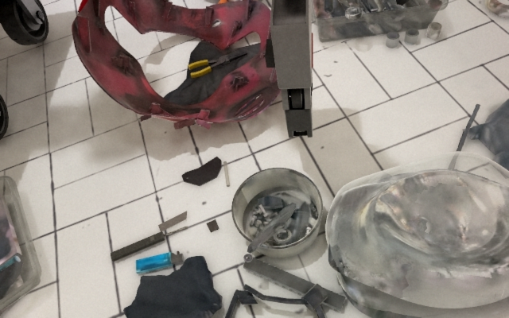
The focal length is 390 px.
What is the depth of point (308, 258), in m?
0.634
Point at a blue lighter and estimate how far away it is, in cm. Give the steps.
Location: (157, 260)
Edge pixels: (136, 267), (183, 256)
Apparent size = sqrt((183 - 136)^2 + (267 - 256)^2) = 48 px
Physical size: about 8.2 cm
Distance from the camera = focal length * physical size / apparent size = 390 * 8.2 / 48 = 66.6 cm
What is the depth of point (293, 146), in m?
0.760
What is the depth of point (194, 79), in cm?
89.2
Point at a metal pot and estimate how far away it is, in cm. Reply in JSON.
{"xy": [275, 186], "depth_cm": 70.8}
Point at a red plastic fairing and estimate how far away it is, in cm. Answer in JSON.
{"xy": [134, 83], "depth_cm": 78.5}
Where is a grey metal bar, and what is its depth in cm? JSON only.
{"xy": [293, 283], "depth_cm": 60.2}
